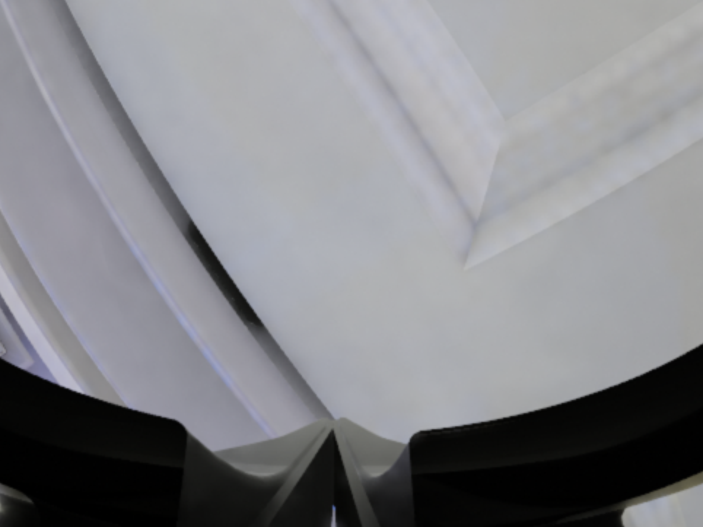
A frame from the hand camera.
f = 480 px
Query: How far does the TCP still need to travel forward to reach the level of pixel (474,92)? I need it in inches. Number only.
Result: 5.8
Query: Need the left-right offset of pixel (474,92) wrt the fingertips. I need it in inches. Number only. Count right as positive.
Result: 2.5
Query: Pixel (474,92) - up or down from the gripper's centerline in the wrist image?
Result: up
